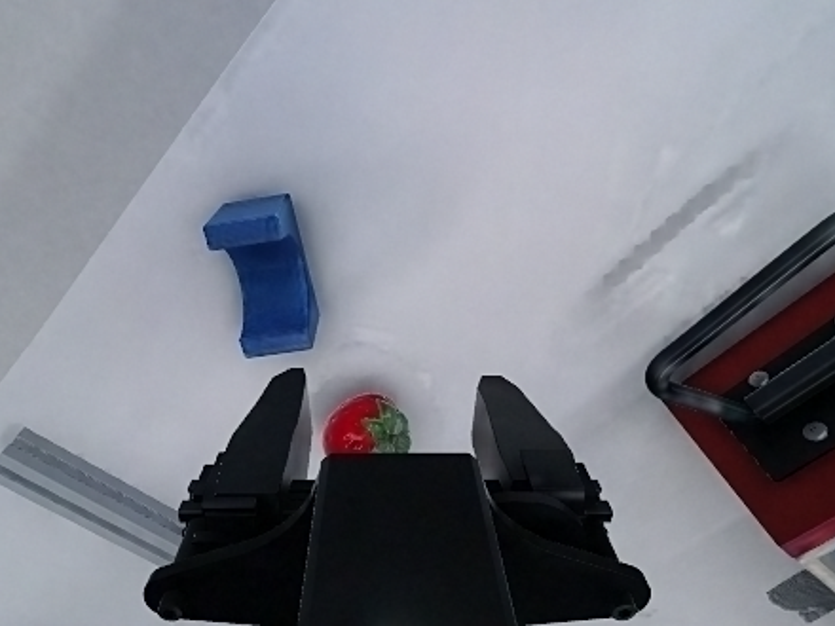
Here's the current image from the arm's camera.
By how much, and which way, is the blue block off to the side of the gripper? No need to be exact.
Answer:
2 inches left
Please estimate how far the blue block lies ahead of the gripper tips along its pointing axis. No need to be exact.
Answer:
roughly 3 inches
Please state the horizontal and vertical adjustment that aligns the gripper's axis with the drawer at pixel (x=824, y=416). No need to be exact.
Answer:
6 inches right, 1 inch down
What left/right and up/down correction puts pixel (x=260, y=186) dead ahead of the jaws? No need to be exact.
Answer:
2 inches left, 2 inches up
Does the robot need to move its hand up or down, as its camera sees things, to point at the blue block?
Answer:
up
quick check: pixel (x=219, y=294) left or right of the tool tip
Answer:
left
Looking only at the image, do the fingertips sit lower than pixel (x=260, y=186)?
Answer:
yes
